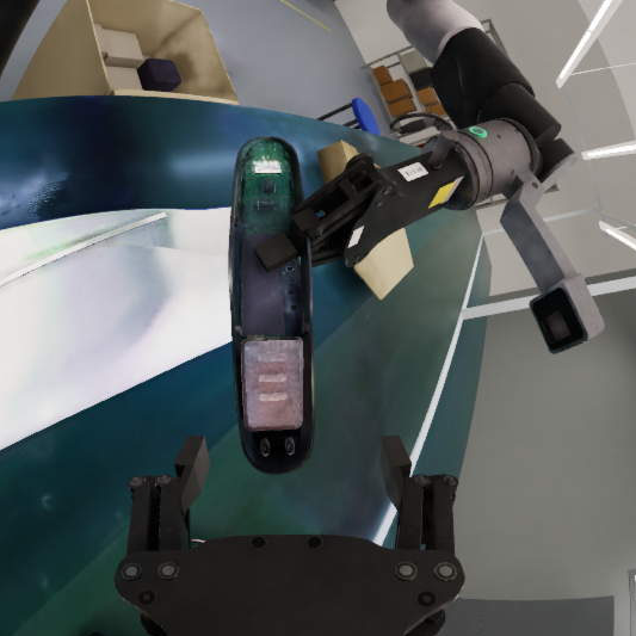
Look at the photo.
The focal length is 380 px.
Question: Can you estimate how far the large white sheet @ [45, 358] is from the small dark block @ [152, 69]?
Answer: 36.5 in

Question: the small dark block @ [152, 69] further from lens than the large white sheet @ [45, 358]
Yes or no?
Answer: Yes

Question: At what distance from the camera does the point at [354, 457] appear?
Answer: 24.2 in

